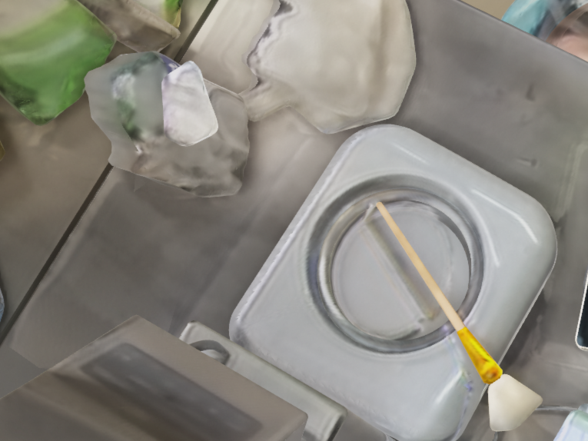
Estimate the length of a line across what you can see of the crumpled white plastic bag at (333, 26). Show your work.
True span ≈ 12.7 cm
Opposite edges: (266, 17), (413, 37)
Span in the image = √((413 - 266)² + (37 - 17)²) = 148 px
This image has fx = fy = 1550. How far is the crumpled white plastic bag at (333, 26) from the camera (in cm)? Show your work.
Distance from the camera = focal length × true span / span in the image = 1550 × 12.7 / 148 = 133.0 cm
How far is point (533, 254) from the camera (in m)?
1.20
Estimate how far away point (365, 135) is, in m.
1.25
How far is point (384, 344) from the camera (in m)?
1.19
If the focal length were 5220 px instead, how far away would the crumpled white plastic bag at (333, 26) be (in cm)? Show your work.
Distance from the camera = focal length × true span / span in the image = 5220 × 12.7 / 148 = 447.9 cm
